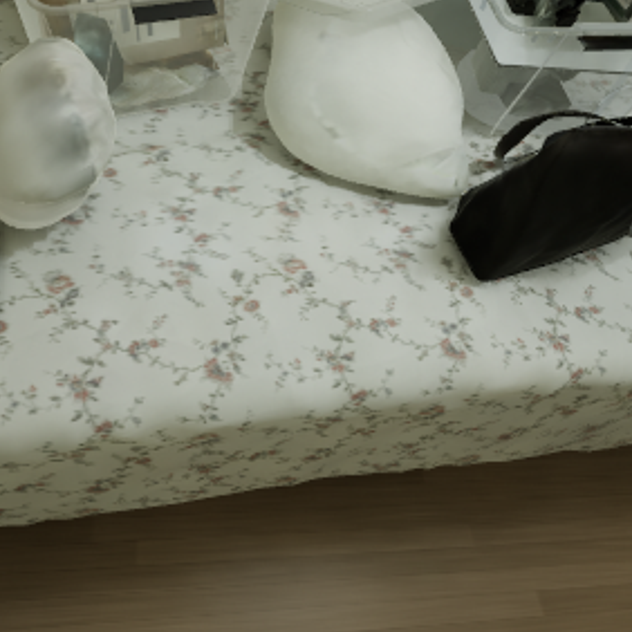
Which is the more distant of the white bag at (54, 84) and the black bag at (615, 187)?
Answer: The black bag is deeper.
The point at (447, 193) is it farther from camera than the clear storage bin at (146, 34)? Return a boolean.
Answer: True
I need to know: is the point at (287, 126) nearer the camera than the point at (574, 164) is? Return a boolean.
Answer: False
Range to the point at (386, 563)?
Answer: Looks like 60.7 inches.
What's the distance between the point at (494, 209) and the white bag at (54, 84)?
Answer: About 25.2 inches.
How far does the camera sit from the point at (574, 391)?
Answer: About 39.9 inches.
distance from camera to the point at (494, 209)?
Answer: Roughly 37.5 inches.
